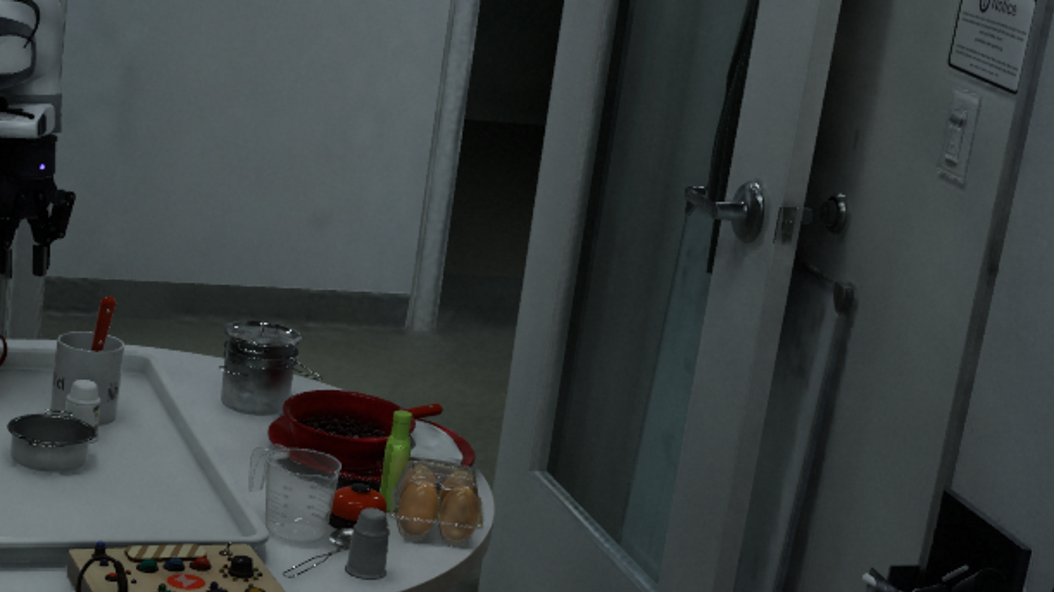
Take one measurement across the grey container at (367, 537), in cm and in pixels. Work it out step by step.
Real size: about 7.7 cm
Endpoints: (364, 579), (370, 507)
Size in the image = sqrt((370 - 364)^2 + (579 - 507)^2) = 72 px
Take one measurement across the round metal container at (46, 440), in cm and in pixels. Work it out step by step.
Real size: about 8.7 cm
Endpoints: (12, 436), (89, 445)
Size in the image = sqrt((89 - 12)^2 + (445 - 436)^2) = 78 px
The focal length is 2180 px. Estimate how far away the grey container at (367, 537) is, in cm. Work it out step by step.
Depth = focal length * real size / size in the image = 2180 * 7.7 / 72 = 233.1 cm
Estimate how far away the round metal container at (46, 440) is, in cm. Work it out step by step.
Depth = focal length * real size / size in the image = 2180 * 8.7 / 78 = 243.2 cm
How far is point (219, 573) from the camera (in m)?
2.220
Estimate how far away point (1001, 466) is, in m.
2.805
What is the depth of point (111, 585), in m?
2.152
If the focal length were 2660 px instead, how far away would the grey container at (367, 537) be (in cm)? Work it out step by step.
Depth = focal length * real size / size in the image = 2660 * 7.7 / 72 = 284.5 cm
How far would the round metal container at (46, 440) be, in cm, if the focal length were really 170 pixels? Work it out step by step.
Depth = focal length * real size / size in the image = 170 * 8.7 / 78 = 19.0 cm
